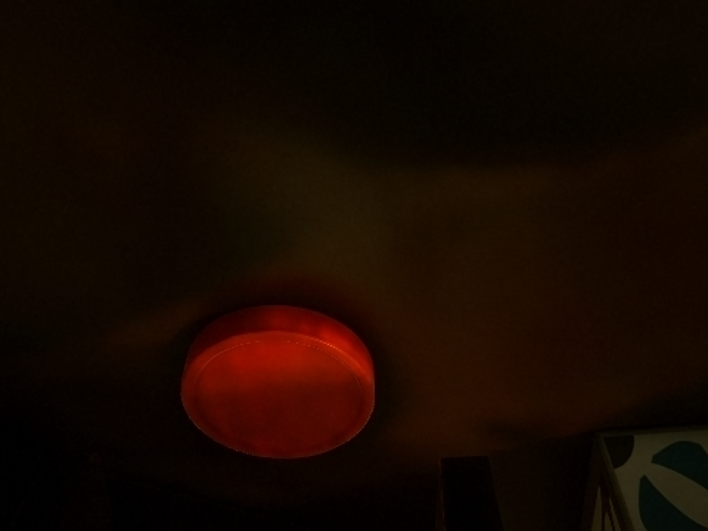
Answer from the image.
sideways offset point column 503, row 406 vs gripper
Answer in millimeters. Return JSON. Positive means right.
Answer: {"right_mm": 38}
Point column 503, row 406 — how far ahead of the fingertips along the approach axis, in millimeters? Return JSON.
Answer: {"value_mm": 25}
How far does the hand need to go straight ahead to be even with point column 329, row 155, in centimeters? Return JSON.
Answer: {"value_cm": 1.4}
